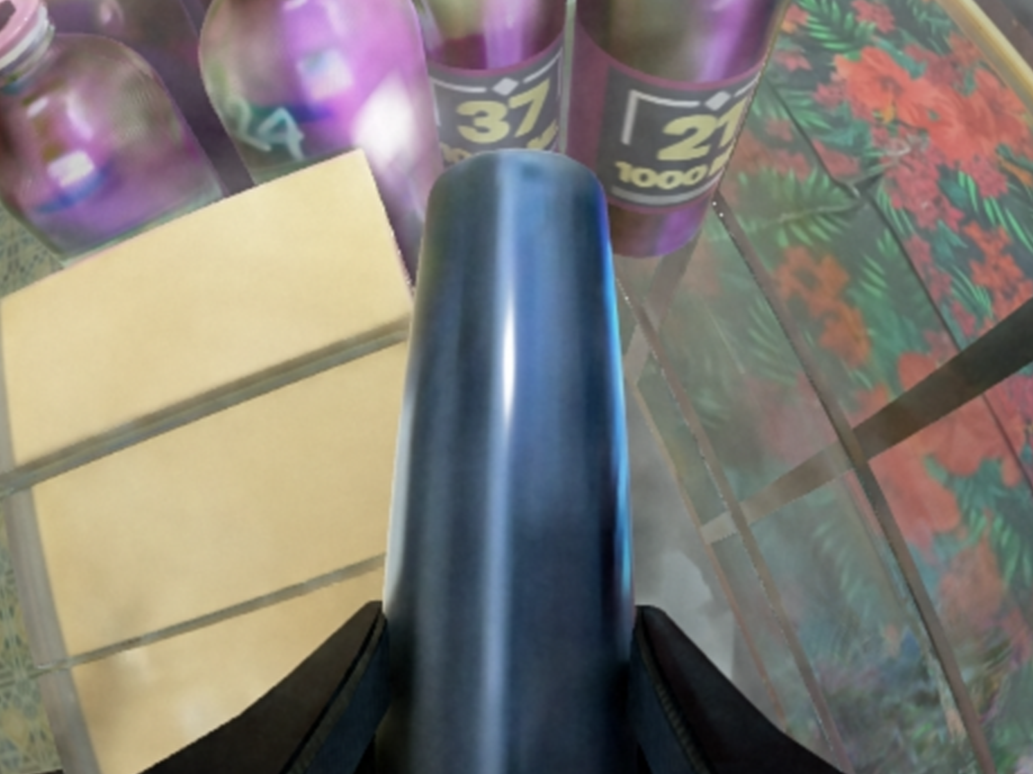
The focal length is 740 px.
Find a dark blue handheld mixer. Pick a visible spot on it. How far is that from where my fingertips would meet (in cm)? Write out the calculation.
Where the fingertips would meet: pixel (506, 646), depth ≈ 9.2 cm
Dark blue handheld mixer: pixel (496, 320), depth ≈ 9.3 cm
Forward = object depth − fingertip depth = 9.3 − 9.2 = 0.1 cm
Right of the fingertips ≈ -0.1 cm
Down from the fingertips ≈ -4.2 cm
Distance = √(forward² + right² + down²) = √(0.1² + (-0.1)² + (-4.2)²) = 4.2 cm
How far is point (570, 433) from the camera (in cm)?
8.8
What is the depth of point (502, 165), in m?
0.104
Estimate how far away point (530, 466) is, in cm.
8.5
